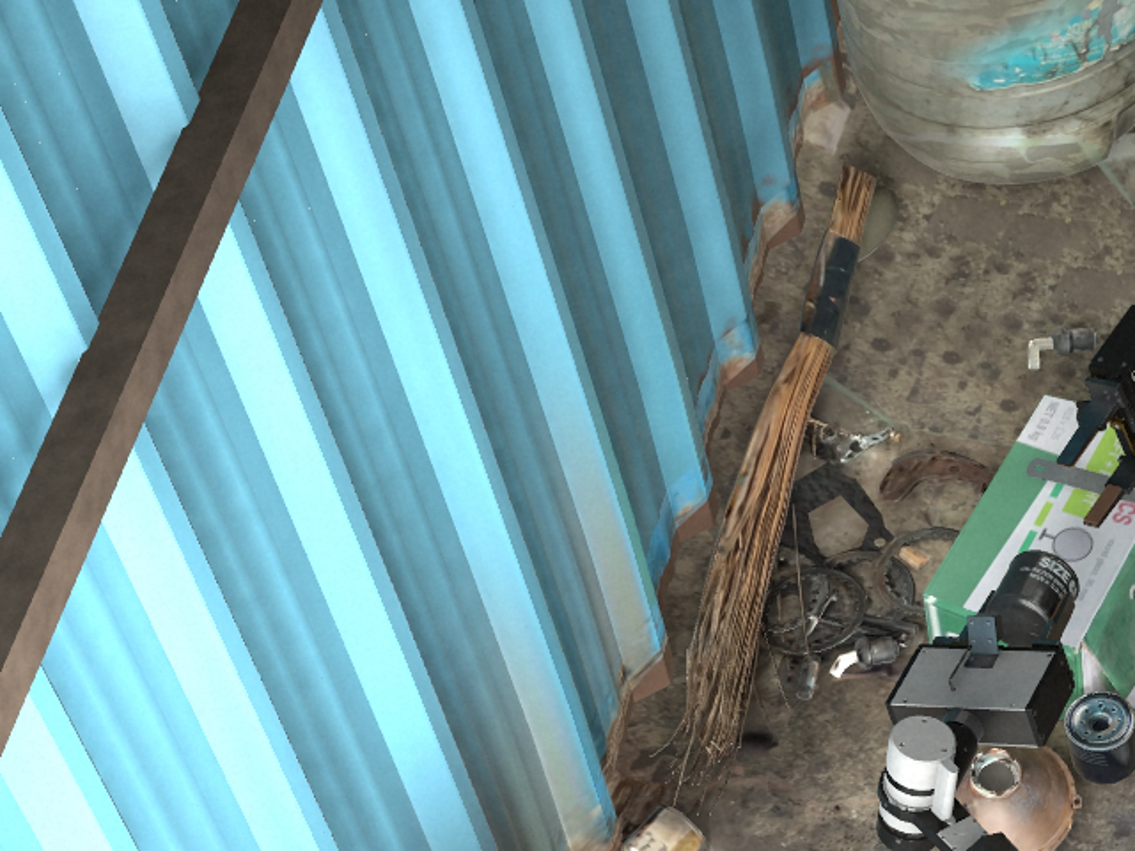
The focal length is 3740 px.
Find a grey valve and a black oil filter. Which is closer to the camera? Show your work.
Grey valve: pixel (1064, 341), depth ≈ 390.6 cm
Black oil filter: pixel (1111, 754), depth ≈ 353.2 cm
Comparison: 353.2 < 390.6
Answer: black oil filter
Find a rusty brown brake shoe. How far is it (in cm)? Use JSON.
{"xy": [910, 467], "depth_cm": 386.1}
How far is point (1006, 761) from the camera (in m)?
3.531
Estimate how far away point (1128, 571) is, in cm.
358.1
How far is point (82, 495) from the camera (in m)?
2.398
